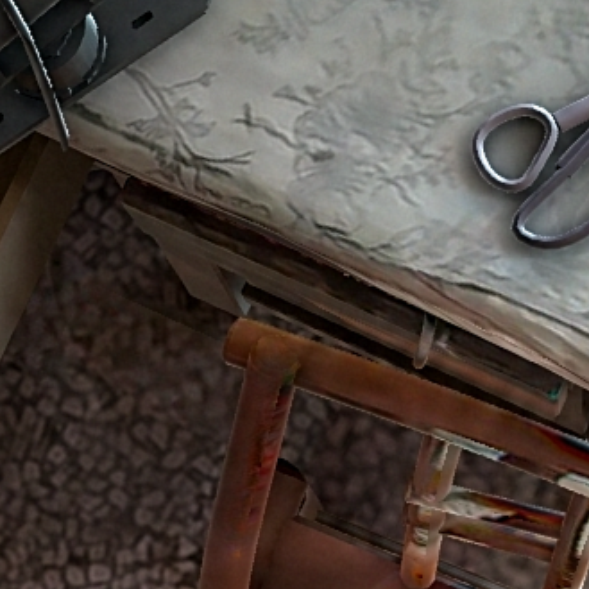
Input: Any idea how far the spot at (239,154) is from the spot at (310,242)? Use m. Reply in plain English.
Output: Going straight from the spot at (239,154) to the spot at (310,242) covers 0.07 m.
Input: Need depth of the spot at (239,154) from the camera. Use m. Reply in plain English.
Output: Looking through the camera, the spot at (239,154) is about 2.04 m away.
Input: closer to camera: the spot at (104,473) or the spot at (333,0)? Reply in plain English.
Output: Between the spot at (104,473) and the spot at (333,0), the one more in the foreground is the spot at (333,0).
